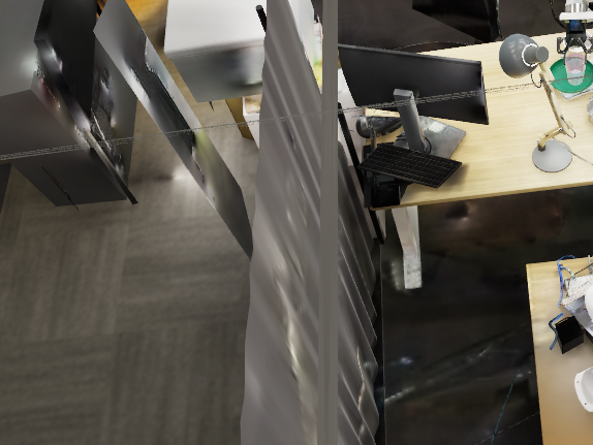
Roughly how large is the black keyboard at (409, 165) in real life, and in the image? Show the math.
Real span ≈ 31.8 cm
Opposite edges: (368, 155), (450, 175)
Apparent span = √((450 - 368)² + (175 - 155)²) = 84 px
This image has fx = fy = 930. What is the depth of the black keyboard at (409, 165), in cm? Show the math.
Depth = focal length × real span / apparent span = 930 × 31.8 / 84 = 352.1 cm
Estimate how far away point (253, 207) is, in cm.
461.2
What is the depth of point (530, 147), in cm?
353.2
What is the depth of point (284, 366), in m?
2.451
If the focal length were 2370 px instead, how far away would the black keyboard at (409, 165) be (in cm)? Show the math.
Depth = focal length × real span / apparent span = 2370 × 31.8 / 84 = 897.2 cm
